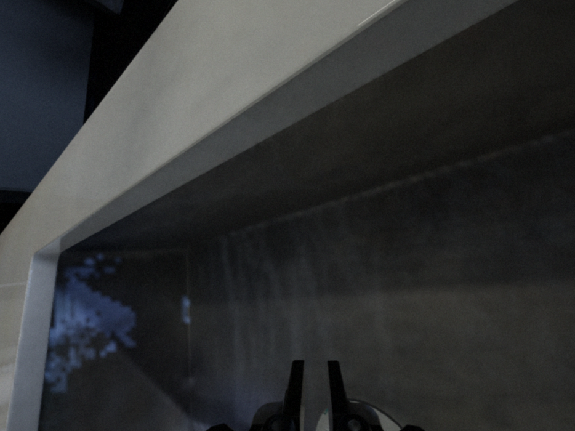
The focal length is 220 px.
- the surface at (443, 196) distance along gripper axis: 0.05 meters.
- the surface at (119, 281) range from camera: 0.29 meters.
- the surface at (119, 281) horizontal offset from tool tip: 0.26 meters to the left.
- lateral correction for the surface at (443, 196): Right.
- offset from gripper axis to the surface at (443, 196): 0.11 meters to the right, then 0.11 meters up.
